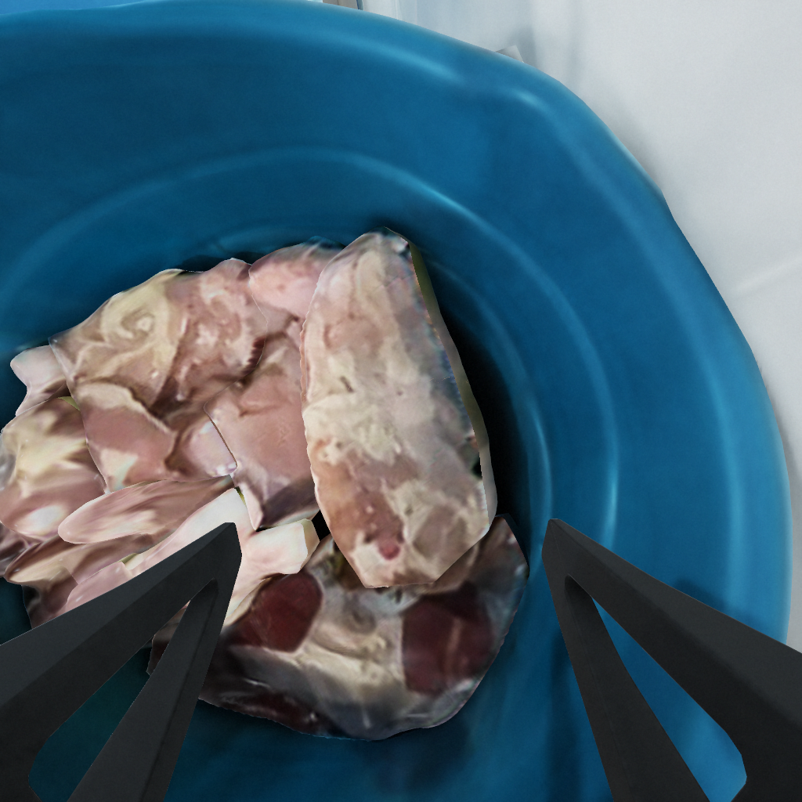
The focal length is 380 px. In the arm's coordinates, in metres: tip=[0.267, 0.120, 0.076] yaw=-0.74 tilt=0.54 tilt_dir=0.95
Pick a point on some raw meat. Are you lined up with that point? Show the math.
Raw meat: at (424, 458)
Spot straight below the gripper: (405, 494)
Gap right in the image ≈ 0.010 m
Gap up in the image ≈ 0.020 m
Image right, in the arm's axes = (cos(yaw), sin(yaw)) = (cos(-0.74), sin(-0.74)) = (0.738, -0.674)
Image up, in the arm's axes = (-sin(yaw), cos(yaw)) = (0.674, 0.738)
Move = gap right × image right + gap up × image up = 0.010 × (0.738, -0.674) + 0.020 × (0.674, 0.738) = (0.021, 0.008) m
Goal = tip + move = (0.267, 0.120) + (0.021, 0.008) = (0.288, 0.128) m
Length of the move = √(0.021² + 0.008²) = 0.022 m
Lined up (within 0.02 m)? 0.022 ≥ 0.02, so no
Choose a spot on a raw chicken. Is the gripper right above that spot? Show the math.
Raw chicken: at (184, 326)
Spot straight below the gripper: (405, 494)
Gap right in the image ≈ -0.134 m
Gap up in the image ≈ 0.097 m
Image right, in the arm's axes = (cos(yaw), sin(yaw)) = (cos(-0.74), sin(-0.74)) = (0.738, -0.674)
Image up, in the arm's axes = (-sin(yaw), cos(yaw)) = (0.674, 0.738)
Move = gap right × image right + gap up × image up = -0.134 × (0.738, -0.674) + 0.097 × (0.674, 0.738) = (-0.034, 0.162) m
Goal = tip + move = (0.267, 0.120) + (-0.034, 0.162) = (0.233, 0.282) m
Length of the move = √((-0.034)² + 0.162²) = 0.166 m
Lined up (within 0.02 m)? 0.166 ≥ 0.02, so no
